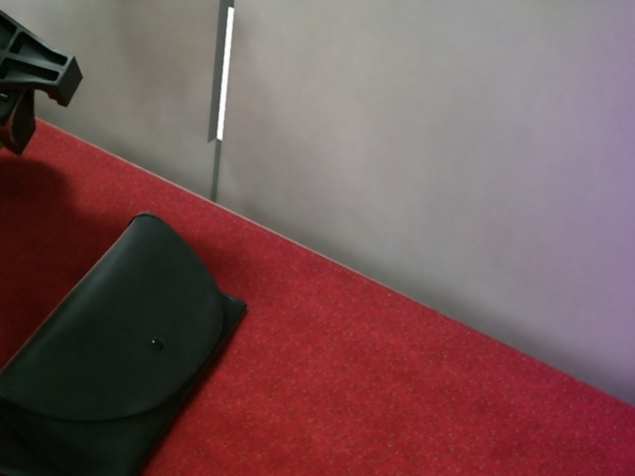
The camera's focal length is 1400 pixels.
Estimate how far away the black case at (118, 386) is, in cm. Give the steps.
Actual size: about 7.4 cm
Edge pixels: (44, 320), (165, 428)
Apparent size = sqrt((165 - 44)^2 + (428 - 320)^2) = 162 px
Depth = focal length * actual size / apparent size = 1400 * 7.4 / 162 = 64.0 cm
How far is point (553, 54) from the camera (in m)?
0.678
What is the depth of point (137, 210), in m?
0.803
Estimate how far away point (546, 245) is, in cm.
72.4
